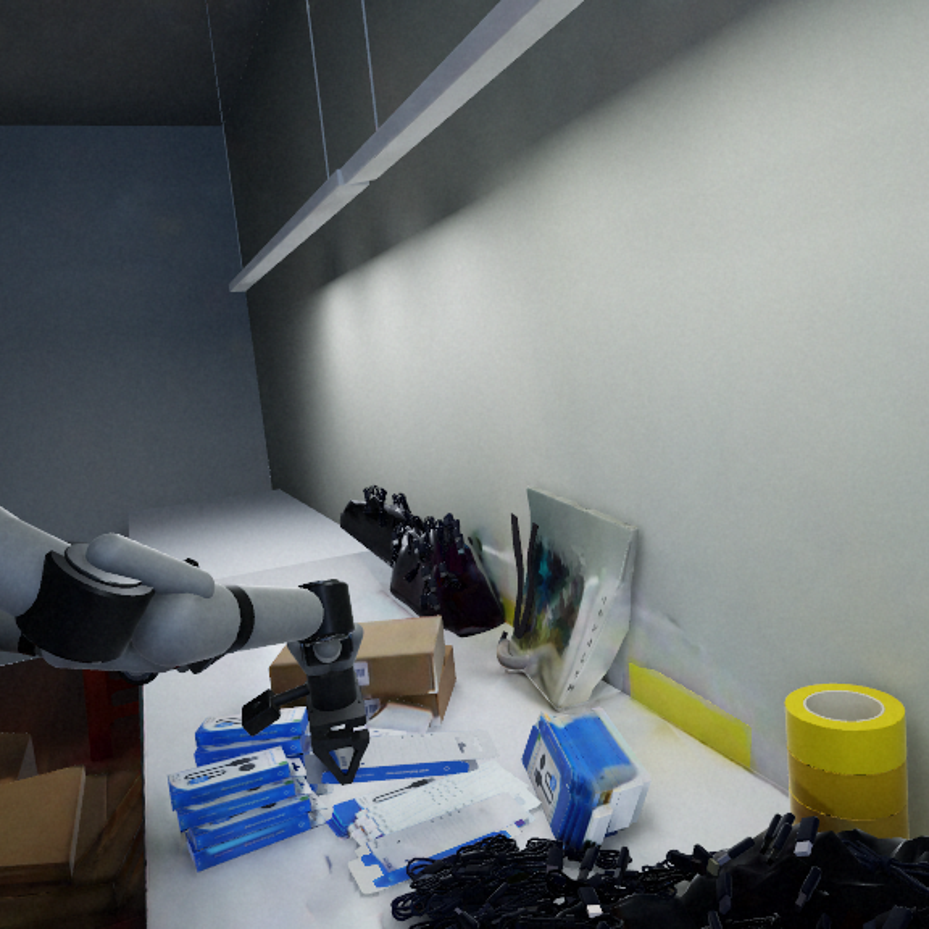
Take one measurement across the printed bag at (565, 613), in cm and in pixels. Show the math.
True span: about 35.6 cm
Edges: (555, 708), (577, 503)
Span in pixels = sqrt((577 - 555)^2 + (708 - 503)^2) = 206 px
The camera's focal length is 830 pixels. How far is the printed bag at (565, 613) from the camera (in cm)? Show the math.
Depth = focal length * true span / span in pixels = 830 * 35.6 / 206 = 143.4 cm
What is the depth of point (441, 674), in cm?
144.2
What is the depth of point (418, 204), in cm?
204.5
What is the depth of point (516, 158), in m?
1.544
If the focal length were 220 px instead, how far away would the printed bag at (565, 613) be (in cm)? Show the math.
Depth = focal length * true span / span in pixels = 220 * 35.6 / 206 = 38.0 cm
